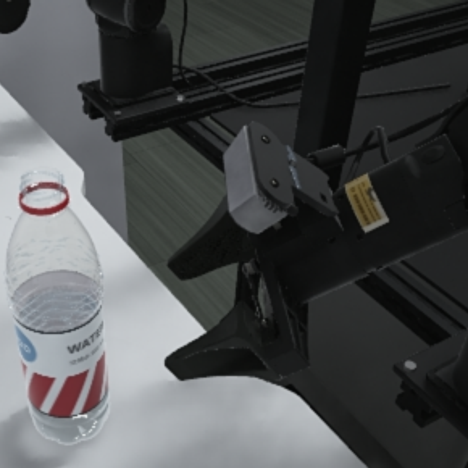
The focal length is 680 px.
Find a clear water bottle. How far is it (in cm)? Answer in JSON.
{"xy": [44, 320], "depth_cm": 43.8}
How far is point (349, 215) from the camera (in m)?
0.404
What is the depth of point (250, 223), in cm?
36.9
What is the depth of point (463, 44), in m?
1.140
